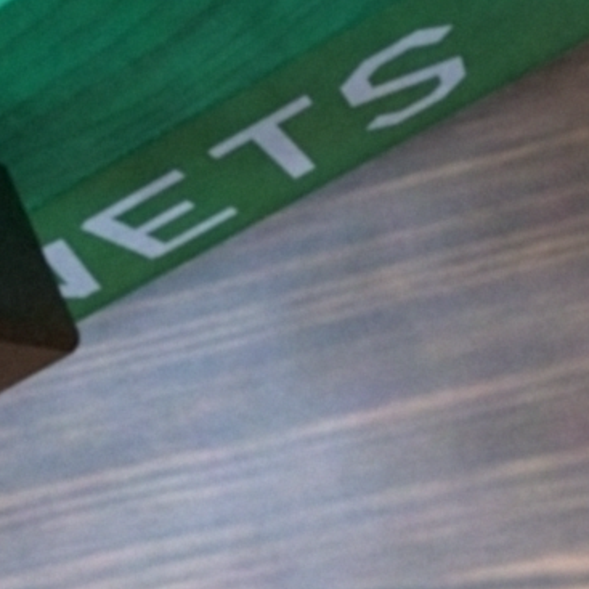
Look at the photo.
[INFO] point (44, 305) z-depth: 11 cm
[INFO] point (174, 552) z-depth: 19 cm
[INFO] point (159, 490) z-depth: 19 cm
[INFO] point (495, 552) z-depth: 17 cm
